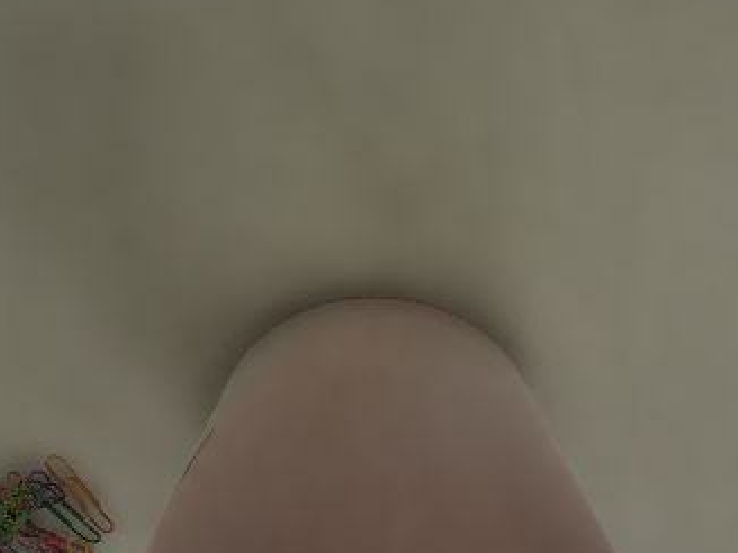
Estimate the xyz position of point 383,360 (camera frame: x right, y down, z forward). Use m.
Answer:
(0.002, 0.014, 0.098)

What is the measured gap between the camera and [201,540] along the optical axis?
63 millimetres

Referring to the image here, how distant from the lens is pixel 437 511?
6.1 centimetres

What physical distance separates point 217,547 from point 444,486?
2.7cm

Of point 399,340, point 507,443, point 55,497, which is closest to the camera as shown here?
point 507,443

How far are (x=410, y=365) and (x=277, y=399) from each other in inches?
0.89

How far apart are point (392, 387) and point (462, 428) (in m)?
0.013

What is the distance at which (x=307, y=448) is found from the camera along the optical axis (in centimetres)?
7.5

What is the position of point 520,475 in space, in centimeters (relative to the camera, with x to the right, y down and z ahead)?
(2.0, 2.6, 7.3)

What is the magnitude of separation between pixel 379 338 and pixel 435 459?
0.038 m

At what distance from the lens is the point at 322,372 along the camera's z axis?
0.096 m

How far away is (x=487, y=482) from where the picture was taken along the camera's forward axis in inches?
2.69

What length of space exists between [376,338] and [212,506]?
47mm

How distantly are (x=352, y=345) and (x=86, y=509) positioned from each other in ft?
0.370

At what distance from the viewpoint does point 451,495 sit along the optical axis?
0.064 m

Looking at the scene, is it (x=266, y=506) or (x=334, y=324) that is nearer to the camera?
(x=266, y=506)

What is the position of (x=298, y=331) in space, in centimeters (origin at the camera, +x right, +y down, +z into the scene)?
(-1.4, 1.1, 11.9)

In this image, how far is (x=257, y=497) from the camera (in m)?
0.067

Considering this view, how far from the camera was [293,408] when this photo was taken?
3.41 inches

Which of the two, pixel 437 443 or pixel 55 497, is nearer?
pixel 437 443

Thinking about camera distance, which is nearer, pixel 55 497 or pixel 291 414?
pixel 291 414

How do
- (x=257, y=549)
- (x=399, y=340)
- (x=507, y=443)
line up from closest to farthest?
1. (x=257, y=549)
2. (x=507, y=443)
3. (x=399, y=340)

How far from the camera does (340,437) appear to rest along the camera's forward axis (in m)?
0.076
